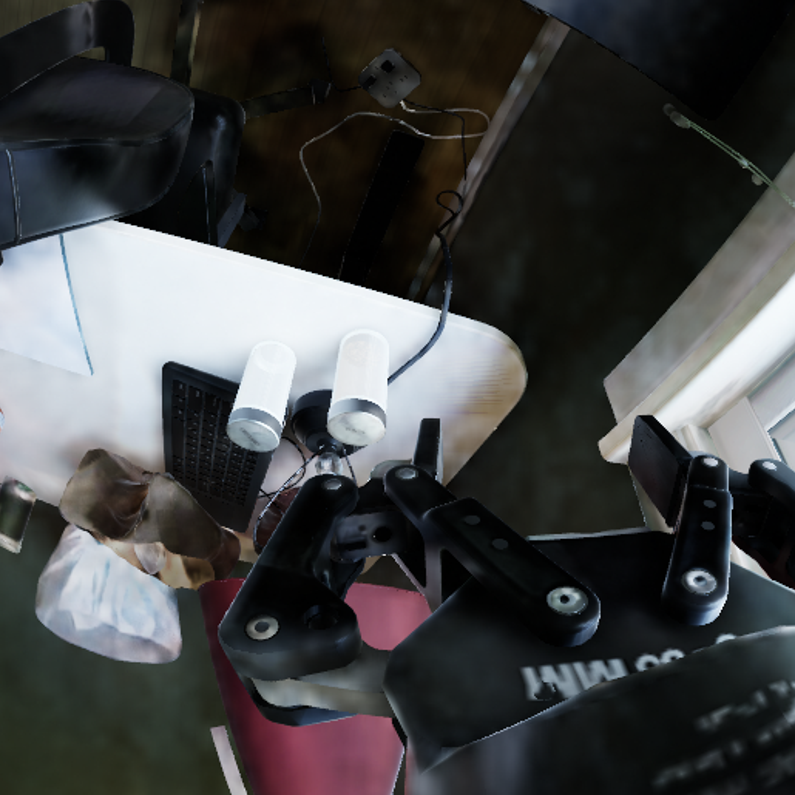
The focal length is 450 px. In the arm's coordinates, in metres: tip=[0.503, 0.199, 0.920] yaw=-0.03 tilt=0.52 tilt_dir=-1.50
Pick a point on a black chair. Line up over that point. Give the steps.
Black chair: at (57, 169)
Where the gripper would land: (445, 56)
Error right in the picture ≈ -0.239 m
Error up in the picture ≈ 0.093 m, ignoring height (the point only appears below the landing spot because of the viewpoint)
Picture right, in the arm's axes = (cos(yaw), sin(yaw)) = (cos(-0.03), sin(-0.03)) = (1.000, -0.030)
Picture up, in the arm's axes = (-sin(yaw), cos(yaw)) = (0.030, 1.000)
Move = error right × picture right + error up × picture up = -0.239 × (1.000, -0.030) + 0.093 × (0.030, 1.000) = (-0.236, 0.100) m
New position = tip + move = (0.503, 0.199) + (-0.236, 0.100) = (0.267, 0.299) m
Distance to move = √((-0.236)² + 0.100²) = 0.256 m
Lined up before moving (within 0.02 m)? 0.256 ≥ 0.02, so no
